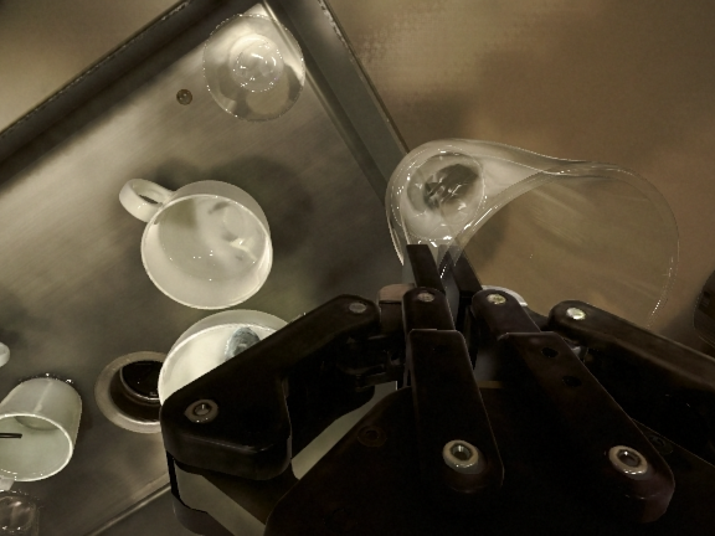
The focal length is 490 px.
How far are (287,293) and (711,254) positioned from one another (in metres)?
0.39

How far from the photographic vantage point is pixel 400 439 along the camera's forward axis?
0.09 m

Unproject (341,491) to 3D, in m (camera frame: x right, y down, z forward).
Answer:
(-0.002, 0.034, 0.074)

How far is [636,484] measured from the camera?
0.07 meters

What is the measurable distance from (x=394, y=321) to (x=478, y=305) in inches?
0.86

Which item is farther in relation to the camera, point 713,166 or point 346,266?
point 346,266

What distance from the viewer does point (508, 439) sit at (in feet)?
0.28

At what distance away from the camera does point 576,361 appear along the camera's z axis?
9.6cm

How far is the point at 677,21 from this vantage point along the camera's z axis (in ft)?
0.98

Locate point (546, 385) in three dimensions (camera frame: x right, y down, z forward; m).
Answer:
(0.034, 0.021, 0.089)

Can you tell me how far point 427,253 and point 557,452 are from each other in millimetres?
84

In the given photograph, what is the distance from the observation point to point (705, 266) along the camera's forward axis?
0.39 m

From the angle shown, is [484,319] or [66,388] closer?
[484,319]

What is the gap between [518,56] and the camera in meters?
0.29

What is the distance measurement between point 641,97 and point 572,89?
5.0 cm

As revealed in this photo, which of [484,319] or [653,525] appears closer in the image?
[653,525]

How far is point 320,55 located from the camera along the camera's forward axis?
383mm
